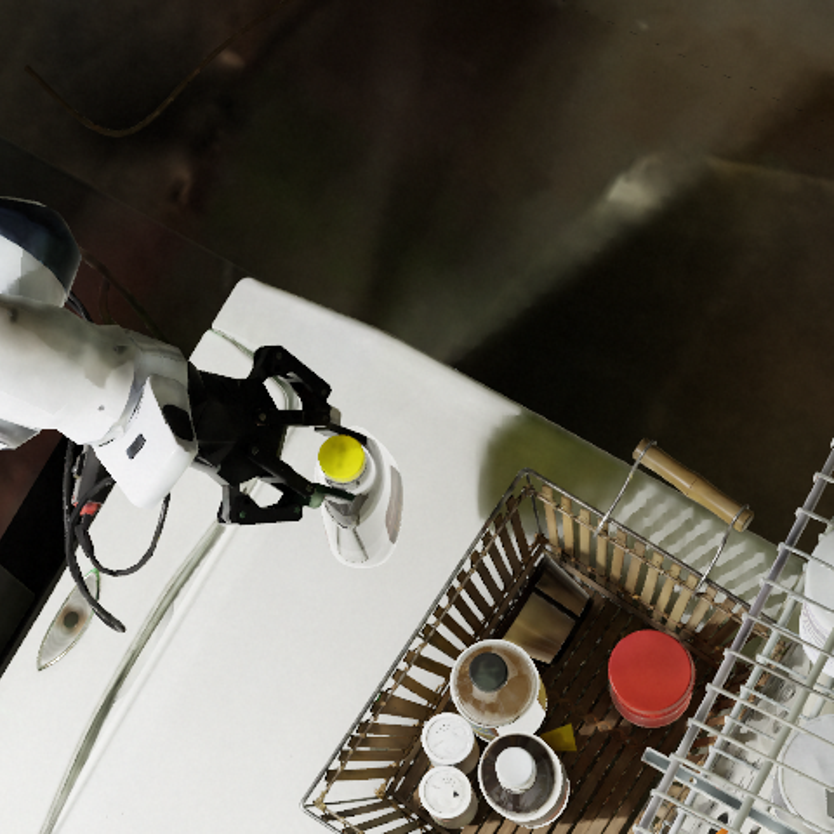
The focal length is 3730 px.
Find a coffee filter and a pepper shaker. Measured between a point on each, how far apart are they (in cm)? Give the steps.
Coffee filter: pixel (553, 603), depth ~ 296.7 cm
Pepper shaker: pixel (450, 787), depth ~ 293.9 cm
Difference across the image ~ 16.6 cm
Depth difference = 296.7 - 293.9 = 2.8 cm
Total distance = sqrt(difference across the image**2 + depth difference**2) = sqrt(16.6**2 + 2.8**2) = 16.8 cm
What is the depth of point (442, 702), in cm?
303.6
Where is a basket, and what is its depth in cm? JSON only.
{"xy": [685, 480], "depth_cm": 293.4}
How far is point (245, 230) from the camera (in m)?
4.101
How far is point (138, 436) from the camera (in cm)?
261.9
